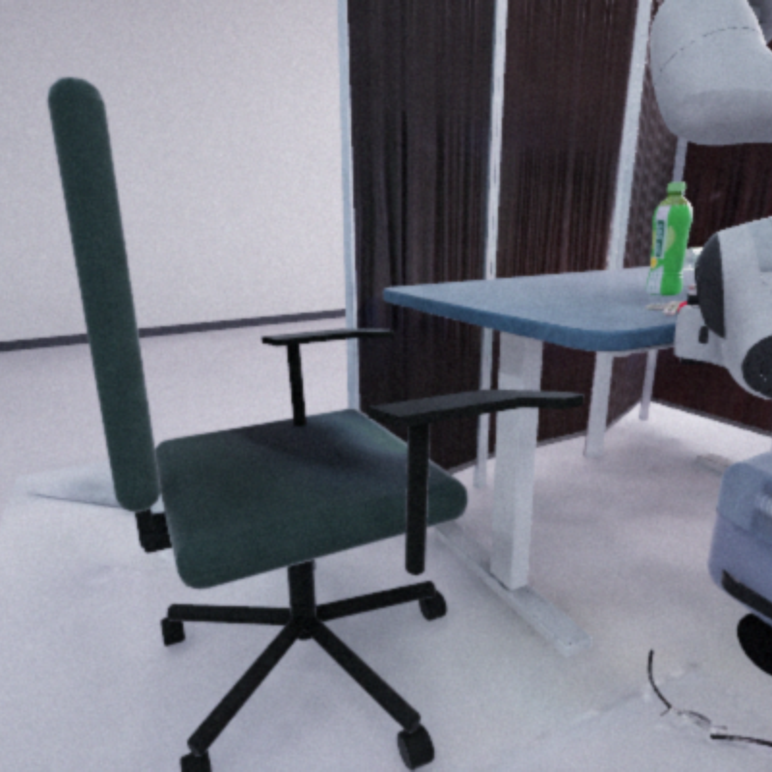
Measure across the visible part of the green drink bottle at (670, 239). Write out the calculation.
Actual span ≈ 19.5 cm
Edges: (665, 295), (675, 191)
Span in the image = sqrt((675 - 665)^2 + (295 - 191)^2) = 104 px
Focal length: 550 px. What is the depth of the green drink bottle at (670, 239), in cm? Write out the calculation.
Distance from the camera = focal length * actual span / span in the image = 550 * 19.5 / 104 = 103.1 cm
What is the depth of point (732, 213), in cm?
195.2
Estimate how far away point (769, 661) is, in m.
1.043
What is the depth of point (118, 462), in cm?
66.5
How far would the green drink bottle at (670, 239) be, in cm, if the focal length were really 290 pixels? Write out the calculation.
Distance from the camera = focal length * actual span / span in the image = 290 * 19.5 / 104 = 54.4 cm
